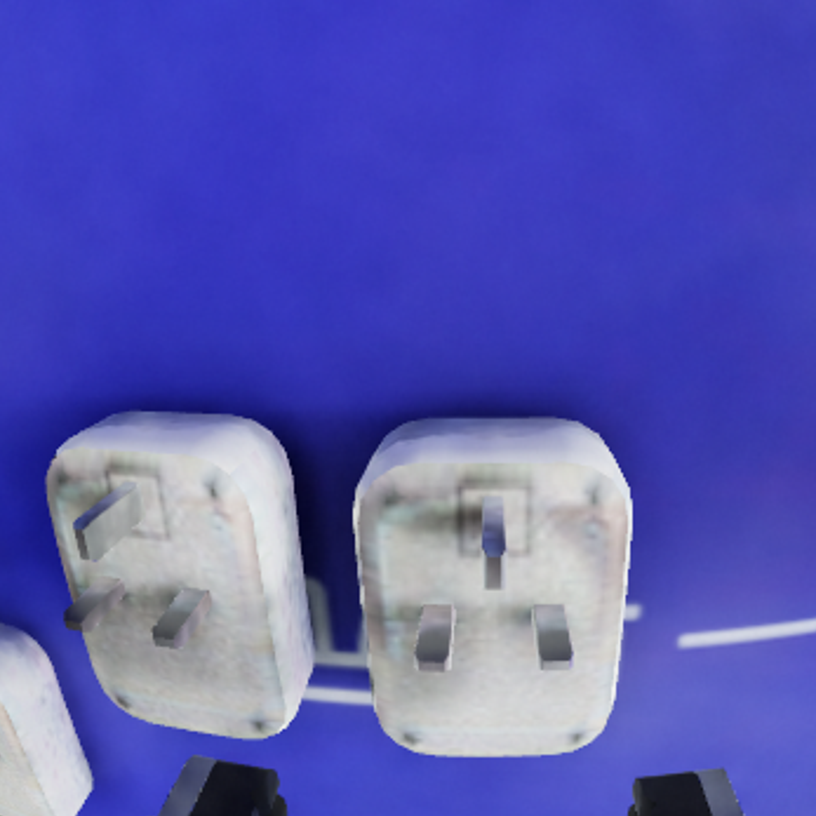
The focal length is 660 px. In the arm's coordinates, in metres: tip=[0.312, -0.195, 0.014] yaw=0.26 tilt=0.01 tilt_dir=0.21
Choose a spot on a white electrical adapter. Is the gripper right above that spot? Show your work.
White electrical adapter: at (168, 532)
Going straight down, the gripper lands at: (461, 671)
Offset right in the image ≈ -0.061 m
Offset up in the image ≈ 0.032 m
Image right, in the arm's axes = (cos(yaw), sin(yaw)) = (cos(0.26), sin(0.26)) = (0.966, 0.257)
Image up, in the arm's axes = (-sin(yaw), cos(yaw)) = (-0.257, 0.966)
Move = offset right * image right + offset up * image up = -0.061 * (0.966, 0.257) + 0.032 * (-0.257, 0.966) = (-0.067, 0.015) m
Goal = tip + move = (0.312, -0.195) + (-0.067, 0.015) = (0.245, -0.180) m
Distance to move = sqrt((-0.067)^2 + 0.015^2) = 0.069 m
Lined up (within 0.02 m)? 0.069 >= 0.02, so no
